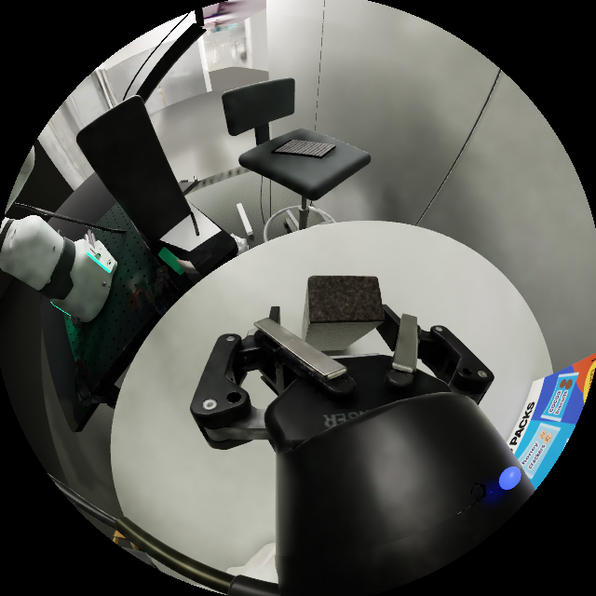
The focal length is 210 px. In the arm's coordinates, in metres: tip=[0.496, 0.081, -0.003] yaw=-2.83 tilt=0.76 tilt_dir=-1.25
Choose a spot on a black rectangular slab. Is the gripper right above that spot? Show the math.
Black rectangular slab: pixel (160, 202)
Going straight down, the gripper lands at: (318, 332)
Error right in the image ~ -0.278 m
Error up in the image ~ 0.240 m
Image right, in the arm's axes = (cos(yaw), sin(yaw)) = (cos(-2.83), sin(-2.83)) = (-0.952, -0.307)
Image up, in the arm's axes = (-sin(yaw), cos(yaw)) = (0.307, -0.952)
Move = error right * image right + error up * image up = -0.278 * (-0.952, -0.307) + 0.240 * (0.307, -0.952) = (0.338, -0.143) m
Target = tip + move = (0.496, 0.081) + (0.338, -0.143) = (0.834, -0.062) m
Length of the move = sqrt(0.338**2 + (-0.143)**2) = 0.367 m
Lined up (within 0.02 m)? 0.367 >= 0.02, so no
